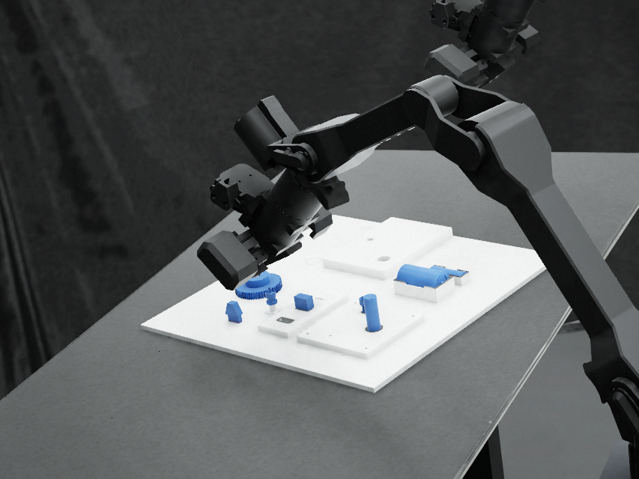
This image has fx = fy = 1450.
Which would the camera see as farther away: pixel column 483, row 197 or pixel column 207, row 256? pixel column 483, row 197
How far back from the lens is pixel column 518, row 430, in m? roughly 2.92 meters
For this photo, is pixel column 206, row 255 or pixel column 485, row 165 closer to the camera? pixel column 485, row 165
